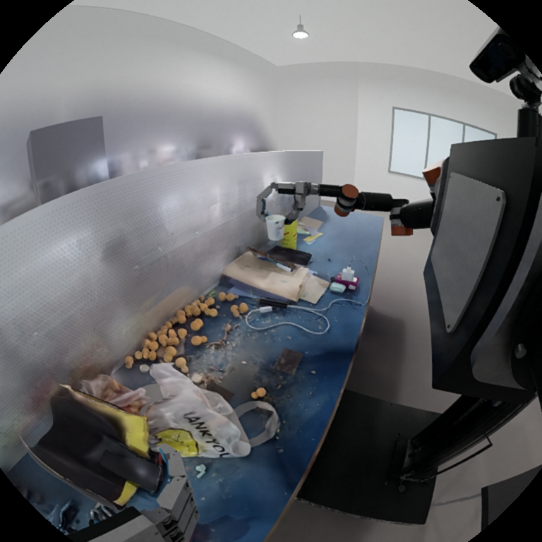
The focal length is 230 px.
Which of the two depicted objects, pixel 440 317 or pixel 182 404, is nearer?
pixel 440 317

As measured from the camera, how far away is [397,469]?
527mm

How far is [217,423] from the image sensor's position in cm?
41.3

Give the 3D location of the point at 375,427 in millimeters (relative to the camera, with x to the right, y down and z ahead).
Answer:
(419, 629, 715)

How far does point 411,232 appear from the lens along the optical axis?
78.1cm

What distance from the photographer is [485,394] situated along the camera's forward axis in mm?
168

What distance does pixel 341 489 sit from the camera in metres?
0.514

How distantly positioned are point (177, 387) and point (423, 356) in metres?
1.730

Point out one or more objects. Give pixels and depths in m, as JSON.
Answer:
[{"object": "beige cardboard sheet", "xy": [285, 282], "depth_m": 0.904}, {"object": "plastic bag", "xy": [194, 419], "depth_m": 0.415}, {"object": "white round container", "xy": [276, 233], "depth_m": 0.796}]

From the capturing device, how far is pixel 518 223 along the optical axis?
104 mm

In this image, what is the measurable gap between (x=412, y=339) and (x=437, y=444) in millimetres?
1283

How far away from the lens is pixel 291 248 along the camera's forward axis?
47.70 inches

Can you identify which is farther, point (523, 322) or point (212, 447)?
point (212, 447)

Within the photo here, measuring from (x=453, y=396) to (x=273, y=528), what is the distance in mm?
1533

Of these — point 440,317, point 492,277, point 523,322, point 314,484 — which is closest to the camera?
point 523,322

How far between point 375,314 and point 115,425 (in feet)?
6.444

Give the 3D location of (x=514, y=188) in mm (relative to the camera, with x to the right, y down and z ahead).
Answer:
(206, -70, 107)

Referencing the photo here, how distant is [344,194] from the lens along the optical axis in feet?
2.541
